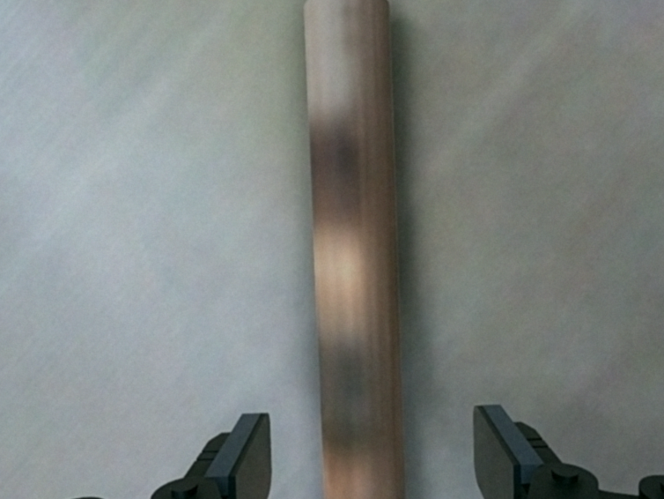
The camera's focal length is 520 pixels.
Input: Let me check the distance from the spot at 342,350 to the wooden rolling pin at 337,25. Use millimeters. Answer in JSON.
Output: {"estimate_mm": 96}
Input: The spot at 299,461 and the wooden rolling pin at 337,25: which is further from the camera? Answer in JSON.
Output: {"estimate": "spot at 299,461"}
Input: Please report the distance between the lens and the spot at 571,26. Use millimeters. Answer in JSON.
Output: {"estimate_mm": 172}
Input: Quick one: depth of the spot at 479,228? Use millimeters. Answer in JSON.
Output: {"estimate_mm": 180}
